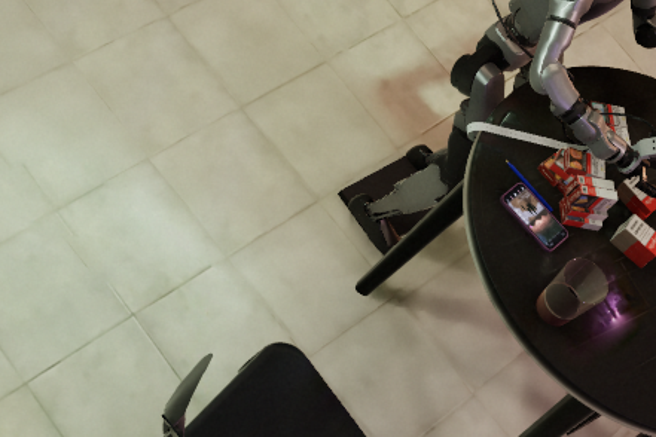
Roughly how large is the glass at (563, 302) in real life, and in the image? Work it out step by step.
Real size ≈ 16.3 cm
Endpoints: (544, 322), (599, 267)
Size in the image = √((599 − 544)² + (322 − 267)²) = 78 px
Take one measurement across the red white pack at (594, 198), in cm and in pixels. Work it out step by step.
Real size ≈ 9.9 cm
Endpoints: (571, 194), (615, 202)
Size in the image = √((615 − 571)² + (202 − 194)²) = 45 px
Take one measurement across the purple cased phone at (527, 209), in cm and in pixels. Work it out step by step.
Real size ≈ 16.1 cm
Endpoints: (508, 189), (559, 244)
Size in the image = √((559 − 508)² + (244 − 189)²) = 75 px
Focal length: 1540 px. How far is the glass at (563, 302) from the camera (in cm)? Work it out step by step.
Distance from the camera = focal length × real size ÷ size in the image = 1540 × 16.3 ÷ 78 = 321.8 cm
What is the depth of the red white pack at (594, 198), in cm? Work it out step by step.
Distance from the camera = focal length × real size ÷ size in the image = 1540 × 9.9 ÷ 45 = 338.8 cm
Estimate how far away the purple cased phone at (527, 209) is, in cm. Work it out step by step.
Distance from the camera = focal length × real size ÷ size in the image = 1540 × 16.1 ÷ 75 = 330.6 cm
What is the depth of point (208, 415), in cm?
309.5
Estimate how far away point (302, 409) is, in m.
3.20
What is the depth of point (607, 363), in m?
3.21
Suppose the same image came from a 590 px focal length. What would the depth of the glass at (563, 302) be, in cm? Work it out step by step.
Distance from the camera = focal length × real size ÷ size in the image = 590 × 16.3 ÷ 78 = 123.3 cm
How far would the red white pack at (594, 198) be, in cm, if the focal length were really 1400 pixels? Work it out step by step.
Distance from the camera = focal length × real size ÷ size in the image = 1400 × 9.9 ÷ 45 = 308.0 cm
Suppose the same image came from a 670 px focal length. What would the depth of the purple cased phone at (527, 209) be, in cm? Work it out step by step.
Distance from the camera = focal length × real size ÷ size in the image = 670 × 16.1 ÷ 75 = 143.8 cm
